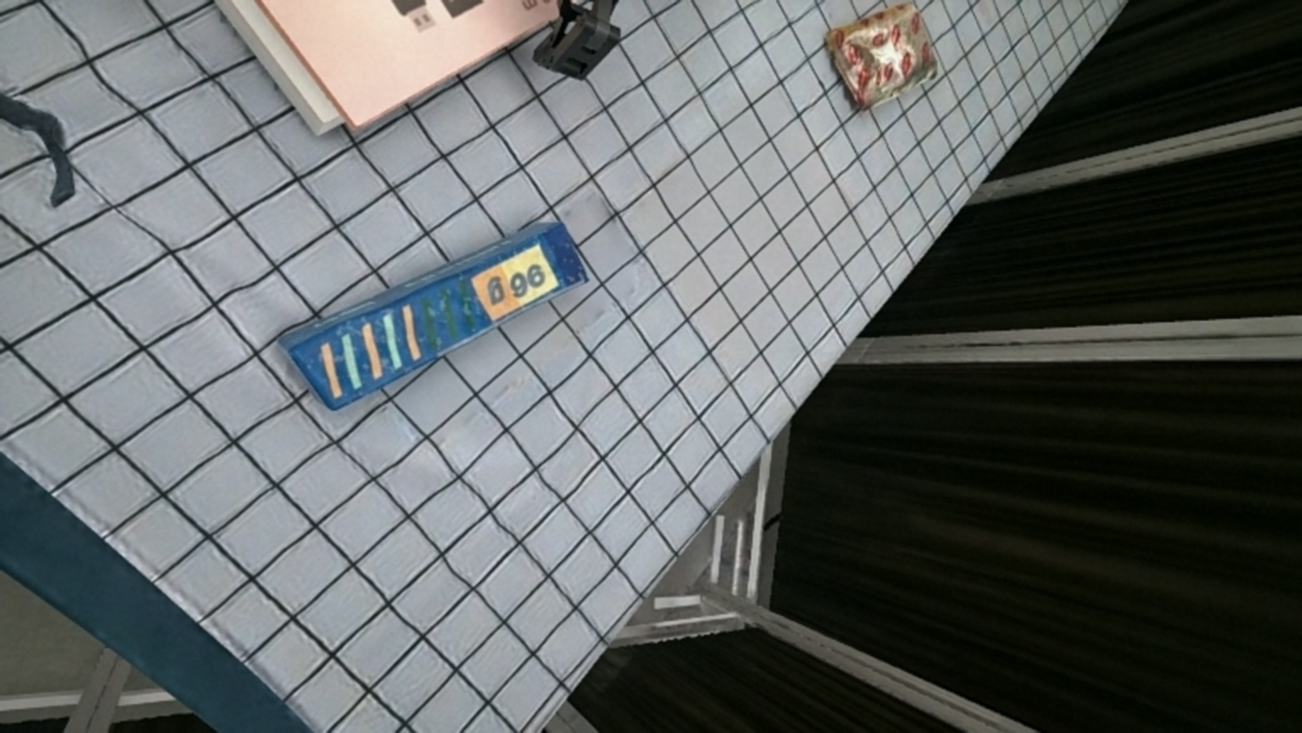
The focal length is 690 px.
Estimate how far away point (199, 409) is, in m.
0.435
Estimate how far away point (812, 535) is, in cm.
128.6
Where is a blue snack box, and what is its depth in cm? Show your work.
Position in the image: (451, 306)
Opposite edges: (300, 377), (577, 253)
Size in the image = sqrt((577 - 300)^2 + (377 - 253)^2) = 303 px
Actual size ≈ 20.6 cm
Depth = focal length * actual size / size in the image = 690 * 20.6 / 303 = 46.9 cm
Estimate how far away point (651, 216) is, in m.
0.605
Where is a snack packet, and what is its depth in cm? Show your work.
Position in the image: (895, 48)
Opposite edges: (868, 15), (899, 94)
Size in the image = sqrt((899 - 868)^2 + (94 - 15)^2) = 85 px
Actual size ≈ 8.7 cm
Depth = focal length * actual size / size in the image = 690 * 8.7 / 85 = 70.6 cm
